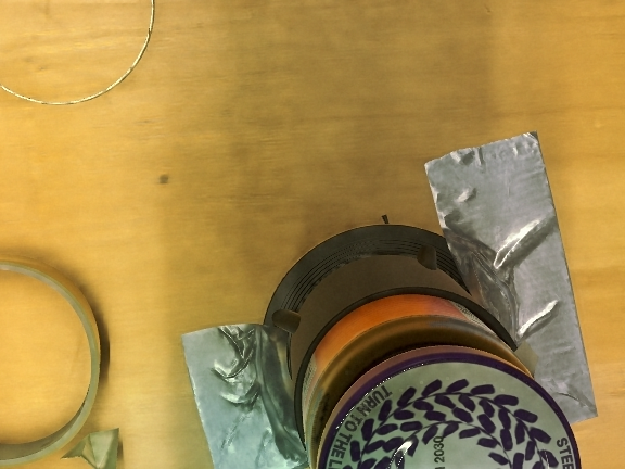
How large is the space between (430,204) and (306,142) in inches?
2.27

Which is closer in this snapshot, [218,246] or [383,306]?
[383,306]

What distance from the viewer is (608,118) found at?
31.8 centimetres

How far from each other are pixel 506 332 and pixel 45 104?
201 mm

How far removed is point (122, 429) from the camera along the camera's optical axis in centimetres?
32.4

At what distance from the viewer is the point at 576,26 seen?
1.030ft

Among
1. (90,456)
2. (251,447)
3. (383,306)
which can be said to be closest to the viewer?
(383,306)

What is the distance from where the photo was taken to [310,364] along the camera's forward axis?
249 millimetres

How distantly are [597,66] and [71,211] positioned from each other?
225mm

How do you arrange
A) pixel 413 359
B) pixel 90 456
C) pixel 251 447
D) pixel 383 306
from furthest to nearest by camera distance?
1. pixel 251 447
2. pixel 90 456
3. pixel 383 306
4. pixel 413 359

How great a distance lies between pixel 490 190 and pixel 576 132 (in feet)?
0.140

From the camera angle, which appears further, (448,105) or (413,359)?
(448,105)

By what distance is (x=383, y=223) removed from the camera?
1.047ft

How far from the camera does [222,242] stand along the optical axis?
31.8 centimetres

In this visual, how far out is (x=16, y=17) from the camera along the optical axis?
0.307 meters

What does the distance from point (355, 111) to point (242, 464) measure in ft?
0.513

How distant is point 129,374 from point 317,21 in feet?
0.544

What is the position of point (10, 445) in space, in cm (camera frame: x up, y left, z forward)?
(-8.8, 12.6, 31.9)

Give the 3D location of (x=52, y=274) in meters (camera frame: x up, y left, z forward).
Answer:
(-0.016, 0.103, 0.302)

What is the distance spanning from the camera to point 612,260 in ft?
1.061

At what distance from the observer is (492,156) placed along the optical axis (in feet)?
1.042

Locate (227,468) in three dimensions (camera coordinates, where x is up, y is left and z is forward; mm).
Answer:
(-100, 36, 327)
